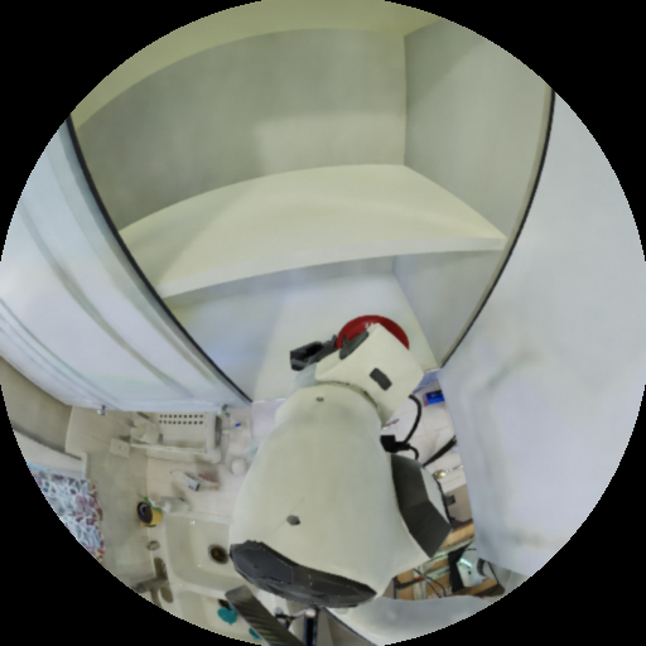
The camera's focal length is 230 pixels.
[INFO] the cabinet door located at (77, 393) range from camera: 297 mm
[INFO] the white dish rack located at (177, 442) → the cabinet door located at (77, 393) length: 576 mm
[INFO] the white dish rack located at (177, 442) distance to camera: 753 mm
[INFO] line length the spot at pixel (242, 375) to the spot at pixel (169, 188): 407 mm
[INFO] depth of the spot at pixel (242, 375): 422 mm
